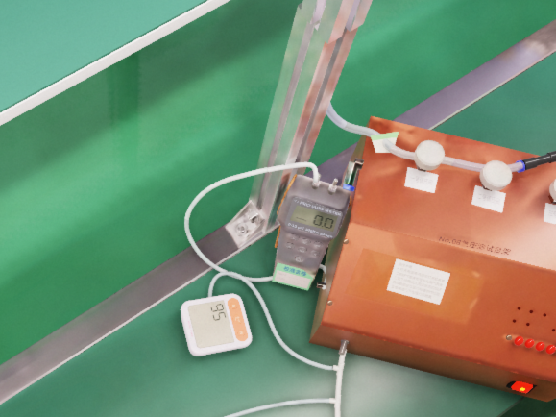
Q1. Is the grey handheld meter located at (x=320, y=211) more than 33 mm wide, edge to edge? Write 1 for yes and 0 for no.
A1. 1

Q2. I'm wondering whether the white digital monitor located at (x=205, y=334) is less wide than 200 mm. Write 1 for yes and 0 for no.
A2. 1

